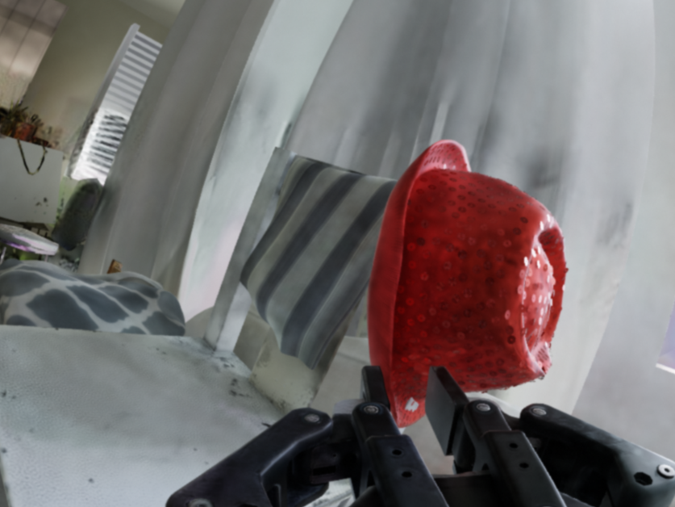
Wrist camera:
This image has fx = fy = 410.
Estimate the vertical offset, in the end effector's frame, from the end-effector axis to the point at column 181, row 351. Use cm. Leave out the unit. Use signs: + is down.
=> 7.8
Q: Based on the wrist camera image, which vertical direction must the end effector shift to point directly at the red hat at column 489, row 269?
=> up
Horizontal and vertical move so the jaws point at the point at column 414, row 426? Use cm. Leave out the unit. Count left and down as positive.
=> -6.9, 16.2
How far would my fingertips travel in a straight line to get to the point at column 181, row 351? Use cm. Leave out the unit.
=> 31.3
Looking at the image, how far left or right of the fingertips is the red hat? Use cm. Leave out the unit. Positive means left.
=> -5.1
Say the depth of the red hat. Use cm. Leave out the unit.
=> 19.1
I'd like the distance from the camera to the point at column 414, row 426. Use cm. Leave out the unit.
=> 42.1
